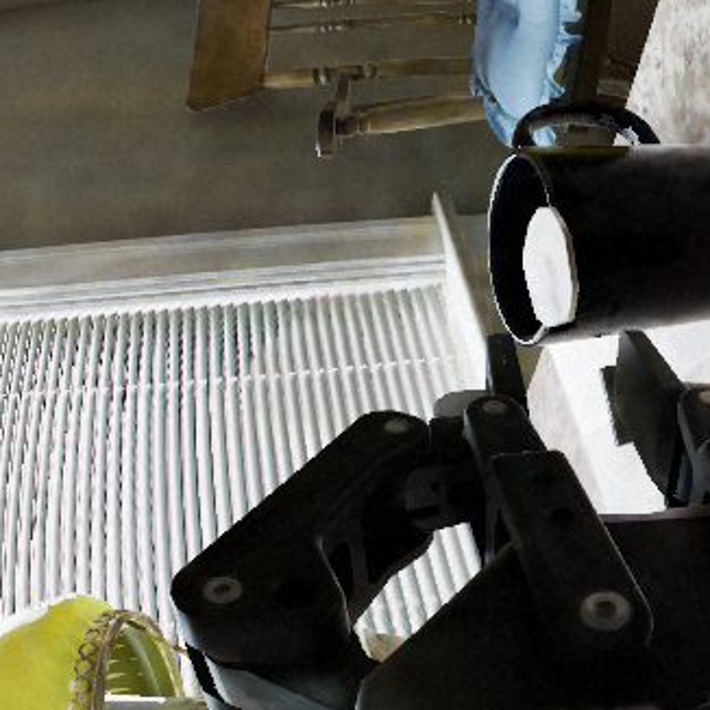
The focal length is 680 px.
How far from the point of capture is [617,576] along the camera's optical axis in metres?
0.074

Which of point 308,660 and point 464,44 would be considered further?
point 464,44

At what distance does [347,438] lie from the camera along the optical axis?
0.384ft

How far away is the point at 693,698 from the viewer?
2.43 inches

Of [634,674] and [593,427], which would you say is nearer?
[634,674]

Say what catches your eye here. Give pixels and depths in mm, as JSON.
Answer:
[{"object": "wooden chair", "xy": [238, 9], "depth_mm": 1065}]

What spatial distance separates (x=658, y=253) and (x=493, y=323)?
0.667m

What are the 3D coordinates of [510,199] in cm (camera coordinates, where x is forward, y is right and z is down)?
(29.4, 7.0, -7.0)

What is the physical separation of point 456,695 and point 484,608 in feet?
0.048

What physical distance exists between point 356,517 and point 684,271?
0.624 feet

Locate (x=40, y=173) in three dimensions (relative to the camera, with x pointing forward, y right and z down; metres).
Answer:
(1.080, -0.563, -0.296)

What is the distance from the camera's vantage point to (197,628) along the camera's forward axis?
81mm

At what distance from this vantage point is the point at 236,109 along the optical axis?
3.914ft

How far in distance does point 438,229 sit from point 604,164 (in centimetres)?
77.0

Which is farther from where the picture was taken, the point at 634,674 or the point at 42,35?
the point at 42,35

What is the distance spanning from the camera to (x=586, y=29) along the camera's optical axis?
0.676 metres

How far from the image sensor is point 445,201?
39.15 inches

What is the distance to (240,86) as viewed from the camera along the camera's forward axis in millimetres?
1098
